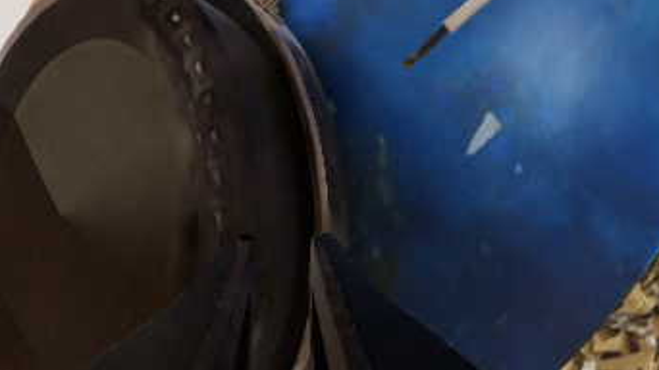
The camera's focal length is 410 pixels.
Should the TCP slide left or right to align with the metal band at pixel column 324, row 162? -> right
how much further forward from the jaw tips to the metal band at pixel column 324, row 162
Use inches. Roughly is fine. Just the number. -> 2
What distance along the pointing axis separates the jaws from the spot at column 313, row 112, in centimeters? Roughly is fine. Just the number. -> 7
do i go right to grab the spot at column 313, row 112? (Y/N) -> Y.
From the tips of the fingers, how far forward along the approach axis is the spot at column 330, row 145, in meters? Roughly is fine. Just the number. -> 0.07
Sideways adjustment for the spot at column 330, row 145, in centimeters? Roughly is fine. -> right by 2
